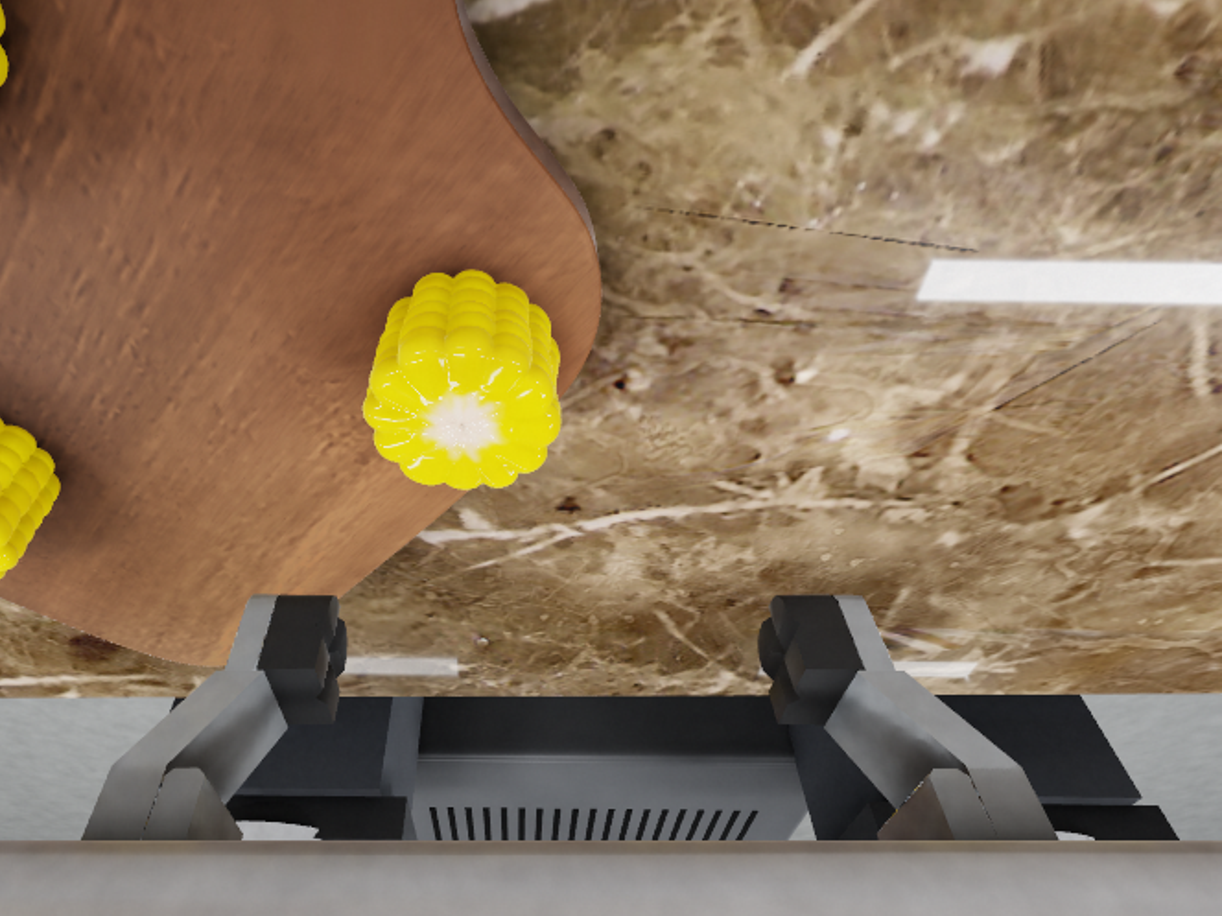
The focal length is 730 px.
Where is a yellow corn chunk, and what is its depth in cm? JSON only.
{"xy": [485, 391], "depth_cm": 15.9}
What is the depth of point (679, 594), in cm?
29.0
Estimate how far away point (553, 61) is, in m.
0.159
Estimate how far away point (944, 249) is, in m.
0.188
